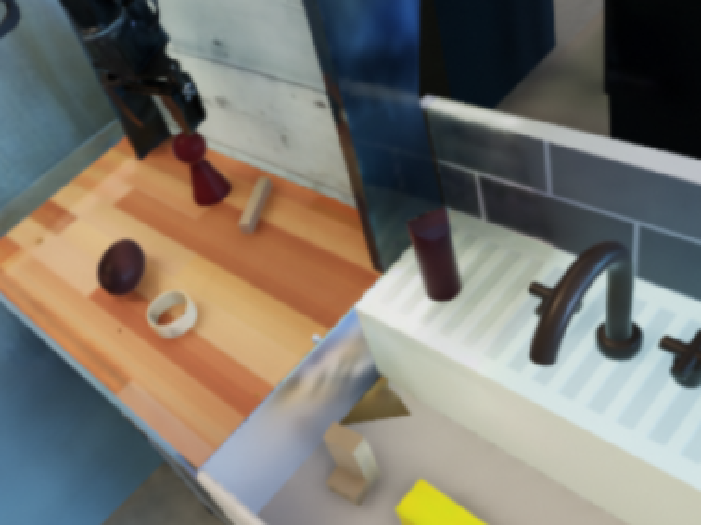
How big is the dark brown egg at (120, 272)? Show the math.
Real span ≈ 4.7 cm
Opposite edges: (120, 241), (120, 294)
Span in the image = 294 - 241 = 53 px
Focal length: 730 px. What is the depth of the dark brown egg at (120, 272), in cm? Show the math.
Distance = focal length × real span / span in the image = 730 × 4.7 / 53 = 64.7 cm
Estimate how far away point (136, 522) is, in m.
1.12
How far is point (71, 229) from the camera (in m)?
0.73
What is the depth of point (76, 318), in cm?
63.9
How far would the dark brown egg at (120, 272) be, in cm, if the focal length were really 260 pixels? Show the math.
Distance = focal length × real span / span in the image = 260 × 4.7 / 53 = 23.1 cm
